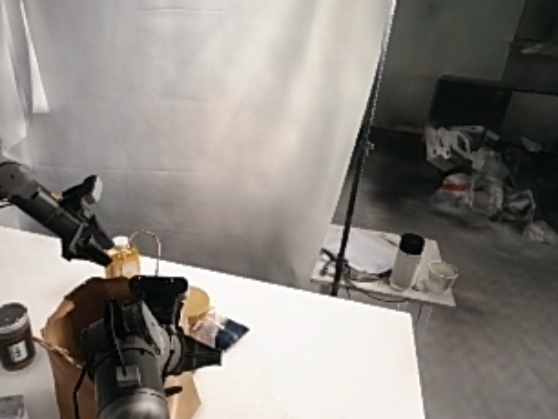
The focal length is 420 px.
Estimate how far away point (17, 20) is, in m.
1.439
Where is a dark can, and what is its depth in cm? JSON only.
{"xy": [11, 352], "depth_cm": 84.7}
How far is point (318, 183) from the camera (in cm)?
128.1
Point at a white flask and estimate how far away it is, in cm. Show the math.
Location: (413, 246)
Edge pixels: (399, 287), (414, 235)
Size in pixels = sqrt((414 - 399)**2 + (287 - 235)**2) = 54 px
Real size ~ 17.9 cm
Depth = focal length * real size / size in pixels = 420 * 17.9 / 54 = 139.2 cm
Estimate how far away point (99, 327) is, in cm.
39.8
